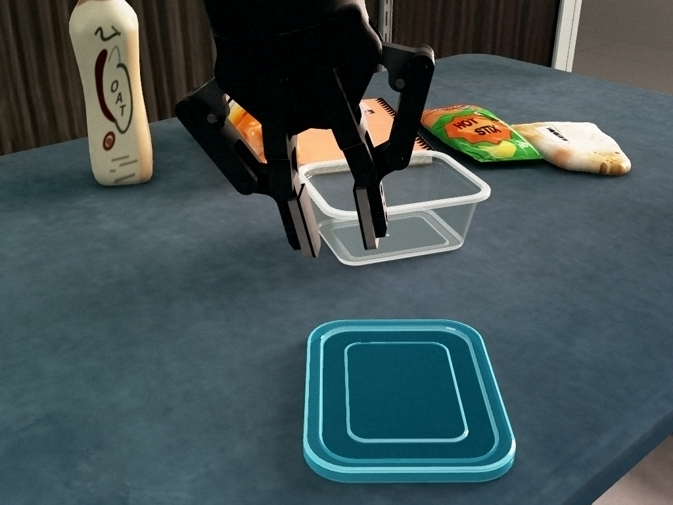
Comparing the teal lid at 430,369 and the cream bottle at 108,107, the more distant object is the cream bottle.
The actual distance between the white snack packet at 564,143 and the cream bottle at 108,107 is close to 48.0 cm.
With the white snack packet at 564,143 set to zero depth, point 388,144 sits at -43.5 cm.
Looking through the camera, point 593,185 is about 76.4 cm away.
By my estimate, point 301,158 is 79.4 cm from the camera.
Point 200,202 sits 72.4 cm from the camera.
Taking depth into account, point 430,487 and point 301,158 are 46.5 cm apart.
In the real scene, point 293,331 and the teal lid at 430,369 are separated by 10.6 cm, point to point.
